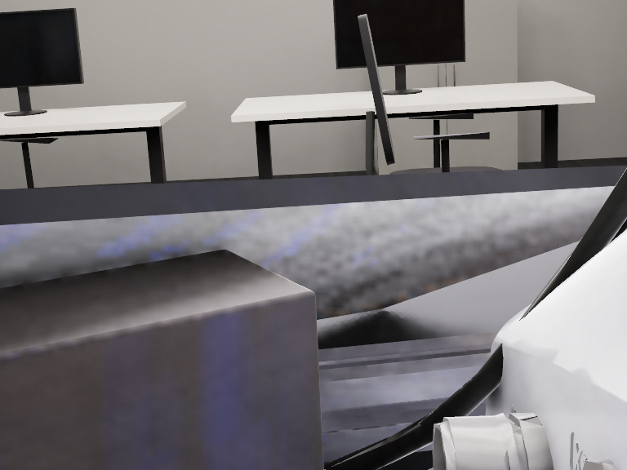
Of the surface at column 107, row 207 and the surface at column 362, row 376, the camera is farther from the surface at column 362, row 376.
Of the surface at column 24, row 411 and the surface at column 414, row 468, the camera is farther from the surface at column 414, row 468.
The scene depth at the surface at column 37, row 293 is 18.9 centimetres.
The surface at column 167, row 234 appears at a camera distance of 18.9 centimetres.
The surface at column 310, row 432 appears at a camera distance of 18.8 centimetres.
Going straight from the surface at column 414, row 468 to the surface at column 107, row 207 covers 18.6 centimetres.
The direct distance between the surface at column 310, row 432 and the surface at column 24, row 411 works out to 5.7 centimetres.
